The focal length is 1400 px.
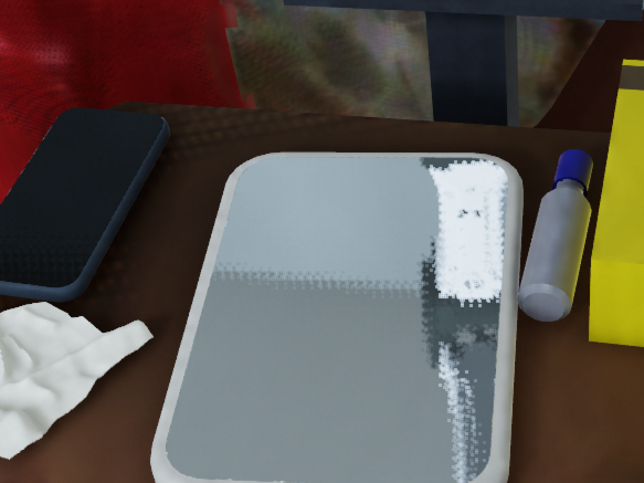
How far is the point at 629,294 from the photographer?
0.629m

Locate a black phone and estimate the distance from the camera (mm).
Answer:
(76, 208), 751 mm

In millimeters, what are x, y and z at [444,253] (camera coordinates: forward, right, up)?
(685, 60, -6)

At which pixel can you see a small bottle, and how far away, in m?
(549, 255), 0.664 m

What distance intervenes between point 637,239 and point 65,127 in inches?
13.60

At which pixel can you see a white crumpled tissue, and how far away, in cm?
[33, 348], 68.6 cm

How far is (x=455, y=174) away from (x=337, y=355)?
135 mm

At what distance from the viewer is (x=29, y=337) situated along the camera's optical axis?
0.691m

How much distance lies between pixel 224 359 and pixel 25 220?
0.536 feet

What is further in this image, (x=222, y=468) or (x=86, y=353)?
(x=86, y=353)

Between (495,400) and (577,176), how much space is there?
0.492 feet

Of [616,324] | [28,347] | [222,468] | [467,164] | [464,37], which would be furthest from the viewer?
[464,37]

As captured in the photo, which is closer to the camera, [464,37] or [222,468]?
[222,468]

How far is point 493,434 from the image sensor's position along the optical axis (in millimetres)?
601

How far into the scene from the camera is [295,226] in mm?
712

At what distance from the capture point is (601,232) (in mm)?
632

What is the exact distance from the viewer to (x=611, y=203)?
0.644 meters

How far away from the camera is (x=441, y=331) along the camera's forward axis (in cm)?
64.8

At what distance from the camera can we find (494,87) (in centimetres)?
92.2

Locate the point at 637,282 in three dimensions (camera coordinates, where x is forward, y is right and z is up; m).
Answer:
(0.623, 0.141, -0.018)
